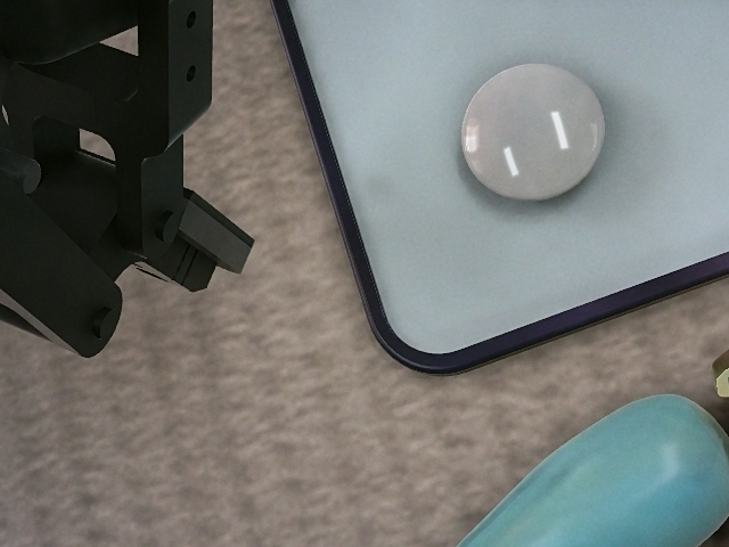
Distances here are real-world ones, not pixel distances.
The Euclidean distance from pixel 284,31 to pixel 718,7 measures 9.3 cm.
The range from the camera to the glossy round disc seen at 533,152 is 32.0 cm.
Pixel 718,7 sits 32.9 cm from the camera.
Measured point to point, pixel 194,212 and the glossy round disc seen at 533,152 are 8.7 cm apart.
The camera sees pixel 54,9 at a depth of 20.1 cm.
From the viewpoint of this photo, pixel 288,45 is 34.9 cm away.
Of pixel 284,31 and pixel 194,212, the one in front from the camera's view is pixel 194,212.
